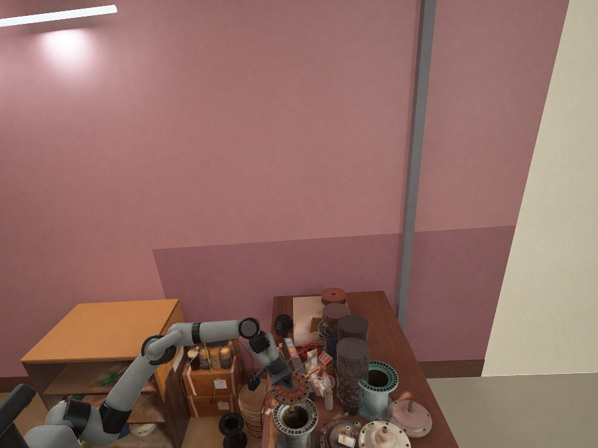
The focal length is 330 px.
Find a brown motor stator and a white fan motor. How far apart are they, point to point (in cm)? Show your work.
Brown motor stator: pixel (296, 393), depth ≈ 106.8 cm
White fan motor: pixel (378, 443), depth ≈ 110.7 cm
Gap in the image plane ≈ 33.7 cm
Depth gap = 110.7 − 106.8 = 3.9 cm
Total distance = √(gap in the image plane² + depth gap²) = √(33.7² + 3.9²) = 33.9 cm
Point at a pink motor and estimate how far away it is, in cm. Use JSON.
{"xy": [414, 417], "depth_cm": 123.2}
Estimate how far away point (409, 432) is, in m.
1.203
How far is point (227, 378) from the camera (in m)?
2.161
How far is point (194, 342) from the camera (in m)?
0.992
